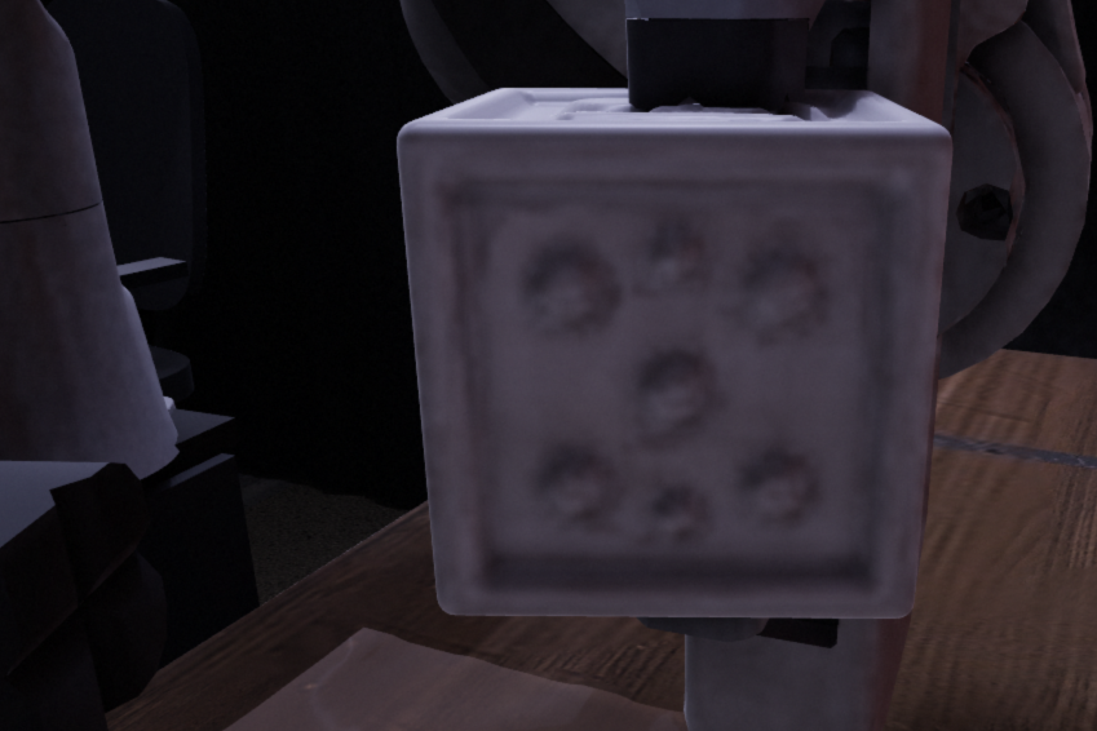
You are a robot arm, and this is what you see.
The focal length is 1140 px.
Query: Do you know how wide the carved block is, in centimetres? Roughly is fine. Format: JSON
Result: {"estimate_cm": 5}
